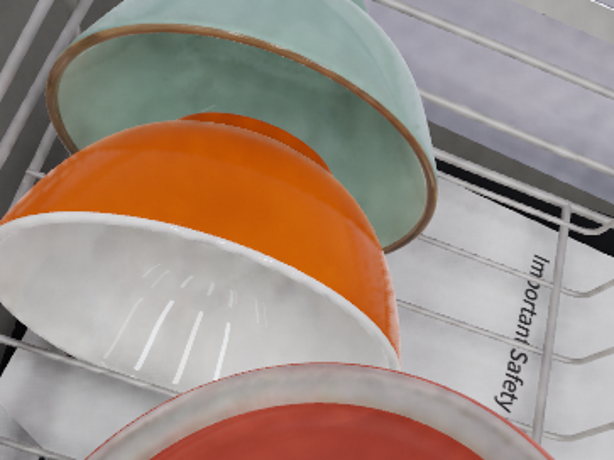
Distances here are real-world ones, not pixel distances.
the spot at (538, 100) to the spot at (350, 403) straight line: 13.9 inches
the spot at (4, 359) to the spot at (300, 219) straight line: 5.8 inches
the spot at (164, 146) to the spot at (493, 137) straight line: 8.9 inches
the spot at (493, 137)/the spot at (350, 403) farther from lens: the spot at (493, 137)
